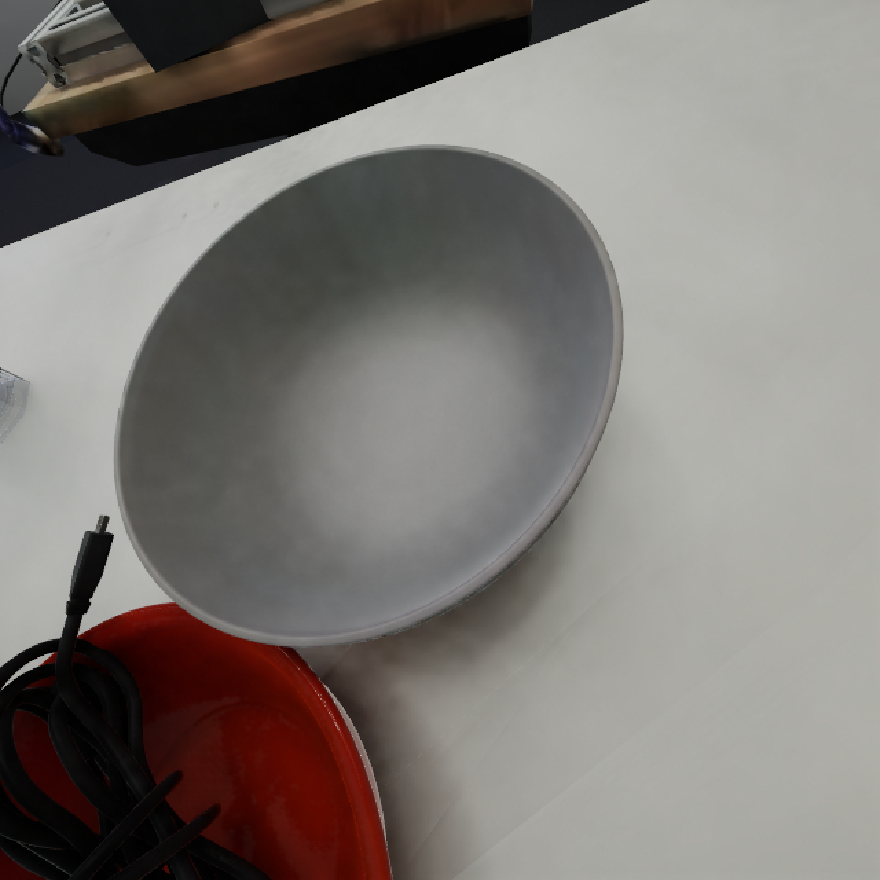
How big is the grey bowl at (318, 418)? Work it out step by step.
True span ≈ 16.7 cm
Opposite edges: (167, 596), (569, 195)
Apparent span = sqrt((569 - 167)^2 + (596 - 195)^2) = 568 px
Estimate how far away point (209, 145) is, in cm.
48.5
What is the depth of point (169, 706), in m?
0.156
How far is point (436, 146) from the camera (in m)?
0.138
